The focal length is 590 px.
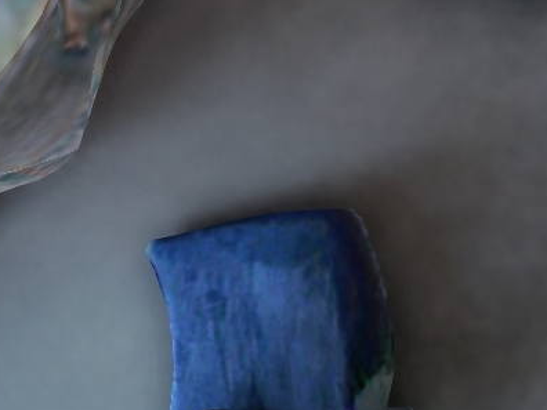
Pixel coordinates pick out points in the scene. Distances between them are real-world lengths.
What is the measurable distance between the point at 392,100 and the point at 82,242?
0.344ft

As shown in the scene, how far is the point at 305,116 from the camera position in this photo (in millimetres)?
177

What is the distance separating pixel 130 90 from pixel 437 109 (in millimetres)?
93

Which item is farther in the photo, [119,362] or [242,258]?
[119,362]

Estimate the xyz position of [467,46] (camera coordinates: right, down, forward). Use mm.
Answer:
(57, -46, 167)

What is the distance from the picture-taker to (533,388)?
0.167m

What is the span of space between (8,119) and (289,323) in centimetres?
8.1

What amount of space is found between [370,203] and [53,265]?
0.100 m

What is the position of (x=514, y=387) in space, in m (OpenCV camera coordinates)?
(0.071, 0.053, 0.168)

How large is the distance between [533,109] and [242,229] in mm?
91

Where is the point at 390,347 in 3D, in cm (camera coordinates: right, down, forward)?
(2.9, 3.5, 14.3)

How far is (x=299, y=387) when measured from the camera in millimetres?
149

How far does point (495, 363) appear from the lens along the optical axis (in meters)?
0.169

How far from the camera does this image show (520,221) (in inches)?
6.55

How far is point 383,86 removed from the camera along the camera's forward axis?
0.172 meters

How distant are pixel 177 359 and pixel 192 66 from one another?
0.086 m

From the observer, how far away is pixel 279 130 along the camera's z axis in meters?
0.178

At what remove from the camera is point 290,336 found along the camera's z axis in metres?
0.151

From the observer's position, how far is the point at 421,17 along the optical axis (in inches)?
6.68
